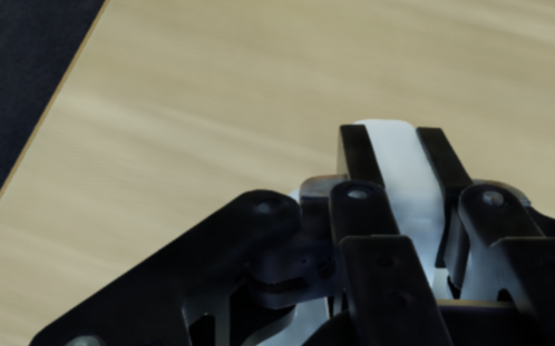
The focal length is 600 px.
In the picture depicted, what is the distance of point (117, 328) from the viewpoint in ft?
0.287

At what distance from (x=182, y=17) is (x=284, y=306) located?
273mm

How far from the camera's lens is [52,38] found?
4.070 feet

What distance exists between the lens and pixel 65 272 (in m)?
0.298

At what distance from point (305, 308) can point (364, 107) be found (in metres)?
0.197

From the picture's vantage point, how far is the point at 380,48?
0.354m

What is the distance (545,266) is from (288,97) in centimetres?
25.1

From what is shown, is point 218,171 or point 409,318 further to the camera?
point 218,171

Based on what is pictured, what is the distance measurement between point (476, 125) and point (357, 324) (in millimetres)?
271

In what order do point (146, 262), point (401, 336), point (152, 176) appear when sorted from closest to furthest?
point (401, 336) → point (146, 262) → point (152, 176)

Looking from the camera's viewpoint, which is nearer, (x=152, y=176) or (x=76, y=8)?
(x=152, y=176)

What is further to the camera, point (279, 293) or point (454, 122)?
point (454, 122)

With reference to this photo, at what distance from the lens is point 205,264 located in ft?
0.336

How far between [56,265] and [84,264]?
0.014 m

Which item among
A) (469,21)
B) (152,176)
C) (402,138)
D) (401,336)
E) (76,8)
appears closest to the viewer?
(401,336)

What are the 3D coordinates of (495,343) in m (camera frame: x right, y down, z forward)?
(0.032, 0.025, 0.089)

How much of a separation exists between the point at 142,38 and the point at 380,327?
30.5 centimetres

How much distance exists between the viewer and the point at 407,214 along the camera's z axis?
0.135 m

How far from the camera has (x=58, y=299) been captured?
293 mm

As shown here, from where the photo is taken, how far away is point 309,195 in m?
0.134

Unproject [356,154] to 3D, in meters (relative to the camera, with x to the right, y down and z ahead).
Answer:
(0.019, -0.005, 0.148)

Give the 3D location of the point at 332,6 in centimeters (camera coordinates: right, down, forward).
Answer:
(3.4, -10.3, 36.6)

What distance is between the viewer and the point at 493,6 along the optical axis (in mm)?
367
